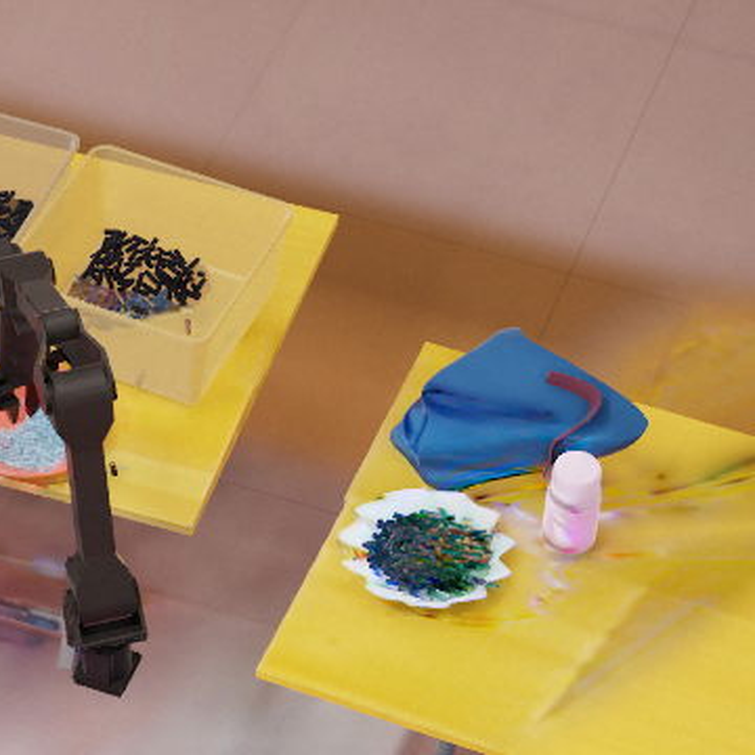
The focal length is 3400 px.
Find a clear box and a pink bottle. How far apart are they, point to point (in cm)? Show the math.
Clear box: pixel (250, 227), depth: about 441.8 cm
Pink bottle: pixel (565, 540), depth: about 410.3 cm
Offset in the image plane: about 53.4 cm
Depth offset = 441.8 - 410.3 = 31.5 cm
Distance = sqrt(offset in the image plane^2 + depth offset^2) = sqrt(53.4^2 + 31.5^2) = 62.0 cm
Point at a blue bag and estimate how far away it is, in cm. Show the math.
Location: (460, 441)
Edges: (424, 480), (587, 373)
Span in pixels = sqrt((587 - 424)^2 + (480 - 373)^2) = 195 px
Physical span: about 24.2 cm
Distance = focal length * physical span / span in pixels = 3400 * 24.2 / 195 = 421.9 cm
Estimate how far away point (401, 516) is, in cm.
413.3
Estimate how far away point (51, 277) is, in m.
3.999
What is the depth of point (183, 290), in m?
4.446
